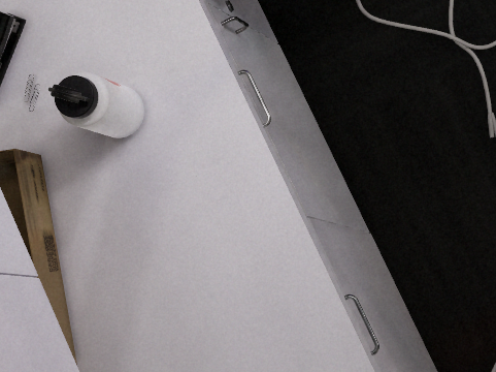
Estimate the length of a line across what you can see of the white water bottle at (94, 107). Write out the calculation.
True size ≈ 8.5 cm
Edge pixels: (87, 128), (104, 78)
Apparent size = √((104 - 87)² + (128 - 78)²) = 53 px
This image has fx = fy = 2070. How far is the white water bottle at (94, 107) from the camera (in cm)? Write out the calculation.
Distance = focal length · true size / apparent size = 2070 · 8.5 / 53 = 332.0 cm
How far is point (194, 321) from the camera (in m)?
3.433
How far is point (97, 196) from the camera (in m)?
3.520
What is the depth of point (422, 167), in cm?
420.7
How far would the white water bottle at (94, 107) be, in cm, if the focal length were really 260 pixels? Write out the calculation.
Distance = focal length · true size / apparent size = 260 · 8.5 / 53 = 41.7 cm
